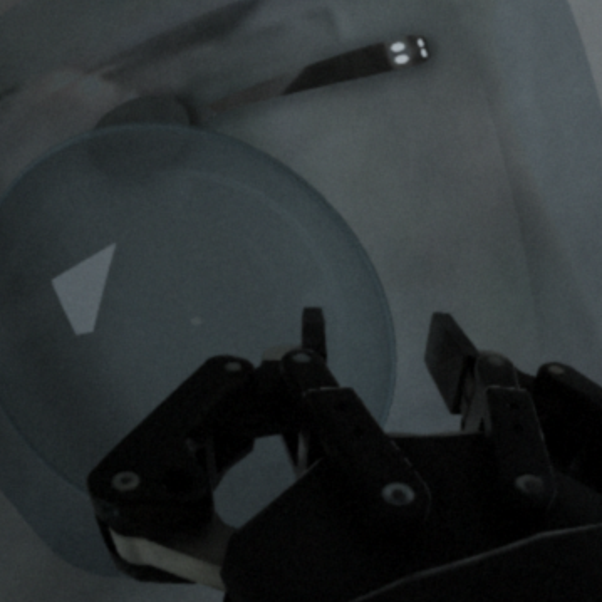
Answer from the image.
Please report the distance between the lens and the spot at pixel (542,570).
Answer:
3.5 centimetres
So how far is the spot at pixel (10,518) from the spot at pixel (341,552)?
Answer:
22.5 centimetres
Find the difference in distance from the camera, the spot at pixel (10,518) versus the spot at pixel (341,552).
Answer:
13.0 centimetres
How far does the spot at pixel (497,428) lie from the point of view of this shot?
Answer:
8.8 centimetres
